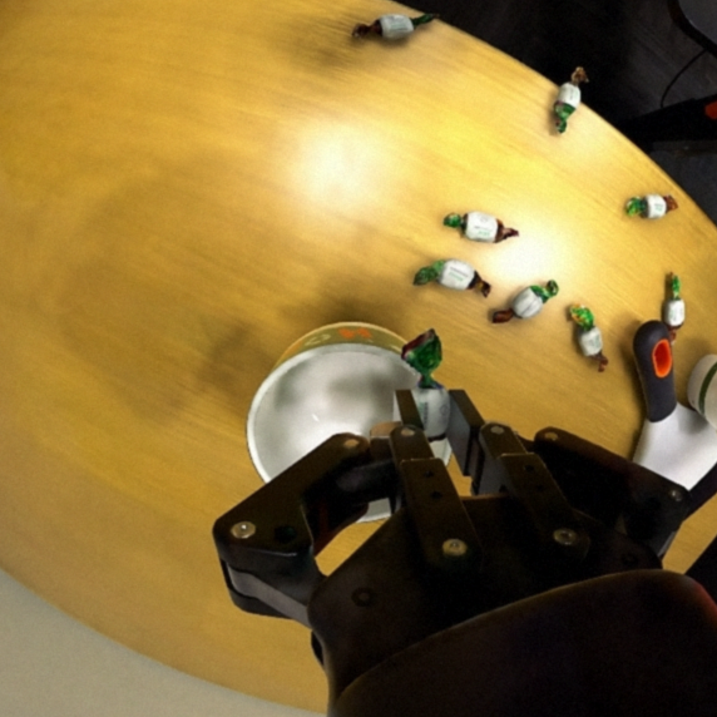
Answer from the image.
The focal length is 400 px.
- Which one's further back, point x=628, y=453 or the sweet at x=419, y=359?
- point x=628, y=453
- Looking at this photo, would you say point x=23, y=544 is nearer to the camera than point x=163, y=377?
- no
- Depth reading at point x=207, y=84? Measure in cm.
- 23.3 cm
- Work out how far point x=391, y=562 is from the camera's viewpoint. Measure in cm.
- 7.6 cm
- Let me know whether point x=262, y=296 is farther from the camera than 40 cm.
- no
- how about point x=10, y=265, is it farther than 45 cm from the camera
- no
